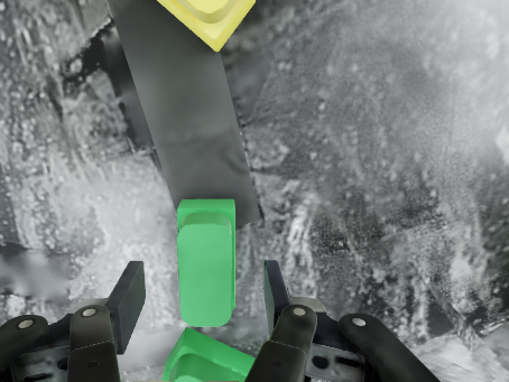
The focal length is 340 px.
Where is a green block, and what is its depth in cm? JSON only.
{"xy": [199, 275], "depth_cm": 17.3}
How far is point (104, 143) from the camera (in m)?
0.191
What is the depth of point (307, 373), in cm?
11.4
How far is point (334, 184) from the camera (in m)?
0.198
